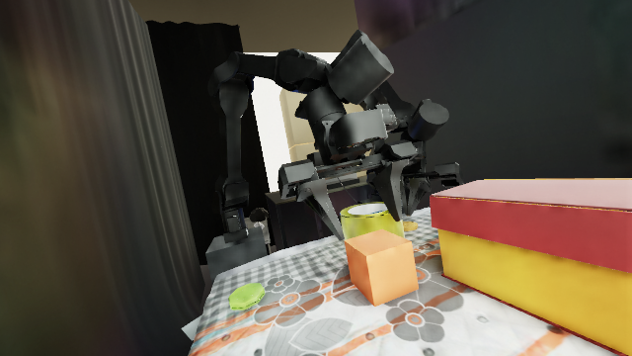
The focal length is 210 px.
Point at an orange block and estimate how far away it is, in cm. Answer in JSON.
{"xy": [376, 275], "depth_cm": 22.2}
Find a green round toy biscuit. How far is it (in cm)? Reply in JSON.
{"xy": [246, 293], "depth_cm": 27.4}
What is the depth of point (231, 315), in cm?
25.1
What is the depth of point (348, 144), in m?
0.215
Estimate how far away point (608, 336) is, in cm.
14.2
